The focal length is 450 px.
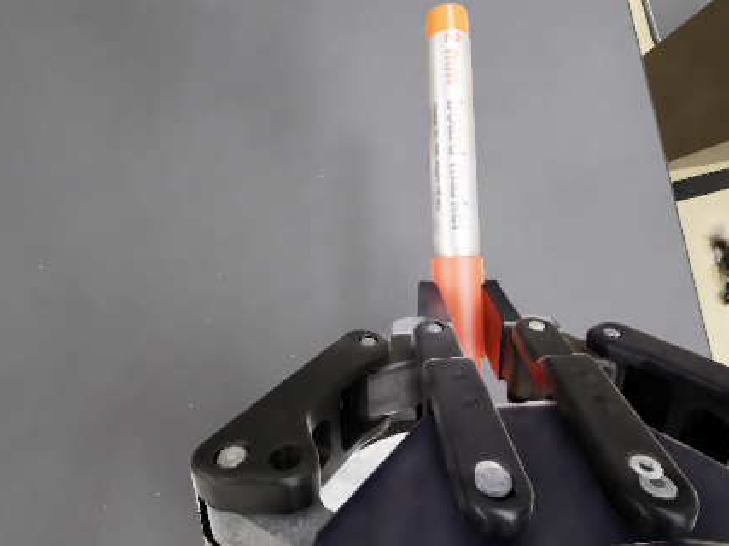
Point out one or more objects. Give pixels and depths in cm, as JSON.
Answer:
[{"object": "marker", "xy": [456, 181], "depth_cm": 16.2}]

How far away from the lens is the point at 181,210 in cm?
27.8

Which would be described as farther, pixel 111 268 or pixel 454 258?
pixel 111 268

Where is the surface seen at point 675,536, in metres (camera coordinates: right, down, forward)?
(0.046, 0.039, 0.064)

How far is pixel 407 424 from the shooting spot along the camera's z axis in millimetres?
270

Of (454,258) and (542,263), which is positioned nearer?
(454,258)

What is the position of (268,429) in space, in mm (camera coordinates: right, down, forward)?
(-19, 31, 91)

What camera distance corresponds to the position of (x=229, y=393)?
27.9cm

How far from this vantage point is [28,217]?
0.919 feet

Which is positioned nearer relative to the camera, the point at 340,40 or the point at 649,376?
the point at 649,376

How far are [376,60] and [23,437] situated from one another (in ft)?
1.01

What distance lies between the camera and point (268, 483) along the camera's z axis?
0.258 feet

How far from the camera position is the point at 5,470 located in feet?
0.93

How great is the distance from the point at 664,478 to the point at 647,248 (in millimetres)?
246

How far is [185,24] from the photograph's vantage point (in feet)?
0.91

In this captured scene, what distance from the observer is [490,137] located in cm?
27.4

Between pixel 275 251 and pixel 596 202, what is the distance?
7.85 inches

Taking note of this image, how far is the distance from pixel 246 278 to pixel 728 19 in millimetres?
804
